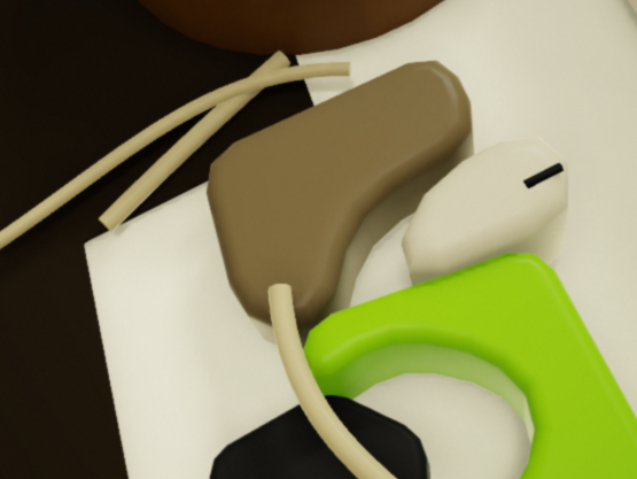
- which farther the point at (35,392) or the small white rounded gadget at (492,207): The point at (35,392).
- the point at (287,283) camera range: 17.9 cm.
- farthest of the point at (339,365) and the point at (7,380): The point at (7,380).
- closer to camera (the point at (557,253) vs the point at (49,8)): The point at (557,253).
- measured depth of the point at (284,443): 17.7 cm.
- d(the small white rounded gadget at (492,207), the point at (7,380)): 10.2 cm.
